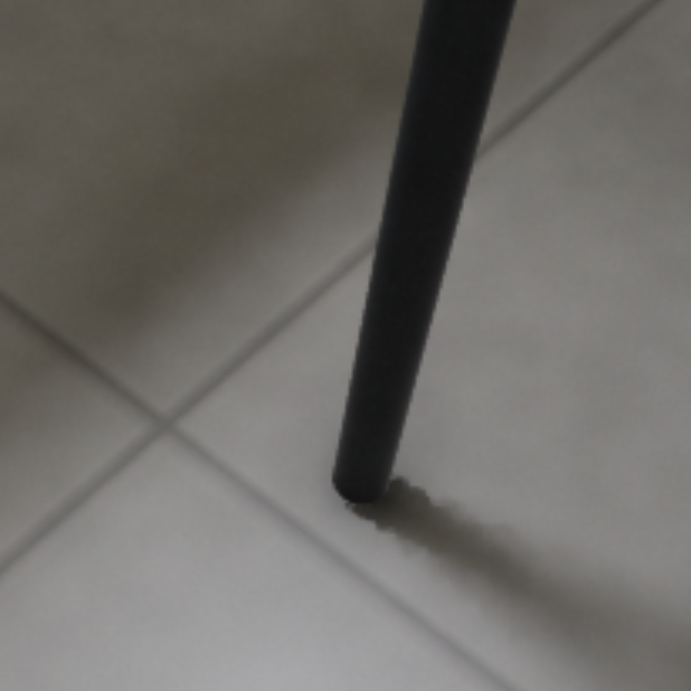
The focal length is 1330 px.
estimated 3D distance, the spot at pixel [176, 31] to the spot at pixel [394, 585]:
32 cm
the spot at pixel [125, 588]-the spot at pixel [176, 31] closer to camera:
the spot at pixel [125, 588]
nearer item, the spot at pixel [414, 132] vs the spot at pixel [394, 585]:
the spot at pixel [414, 132]
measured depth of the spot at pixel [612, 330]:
54 cm
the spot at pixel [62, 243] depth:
59 cm
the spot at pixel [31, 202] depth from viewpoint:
61 cm
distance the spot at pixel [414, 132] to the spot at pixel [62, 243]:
28 cm
